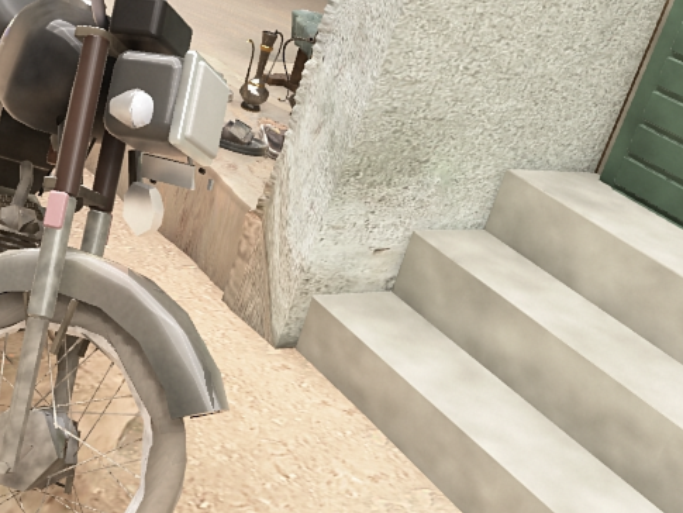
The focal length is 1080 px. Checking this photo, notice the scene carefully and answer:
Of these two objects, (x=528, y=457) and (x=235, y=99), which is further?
(x=235, y=99)

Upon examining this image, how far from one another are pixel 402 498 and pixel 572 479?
37.2 centimetres

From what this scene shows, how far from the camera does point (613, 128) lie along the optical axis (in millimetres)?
3239

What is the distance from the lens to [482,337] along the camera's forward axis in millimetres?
2737

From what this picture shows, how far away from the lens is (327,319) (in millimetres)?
2765

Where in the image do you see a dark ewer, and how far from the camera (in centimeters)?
(254, 96), 376.3 centimeters

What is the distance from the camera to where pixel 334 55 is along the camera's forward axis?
2.698 m

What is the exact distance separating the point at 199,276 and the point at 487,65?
1030 millimetres

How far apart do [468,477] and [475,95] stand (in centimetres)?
100.2

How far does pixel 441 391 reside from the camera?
254.6cm

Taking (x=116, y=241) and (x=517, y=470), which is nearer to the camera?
(x=517, y=470)

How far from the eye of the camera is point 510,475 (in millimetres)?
2305

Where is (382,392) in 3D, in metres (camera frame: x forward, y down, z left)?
(2.611, 0.329, -0.099)

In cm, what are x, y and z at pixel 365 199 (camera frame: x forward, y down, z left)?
(276.4, -14.6, -6.1)

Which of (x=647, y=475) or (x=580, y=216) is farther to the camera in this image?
(x=580, y=216)

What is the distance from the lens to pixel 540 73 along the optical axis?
2.929 m

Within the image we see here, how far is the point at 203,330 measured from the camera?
2817 mm

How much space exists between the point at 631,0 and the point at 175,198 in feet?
4.755

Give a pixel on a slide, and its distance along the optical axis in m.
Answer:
[242, 140], 3.339 m
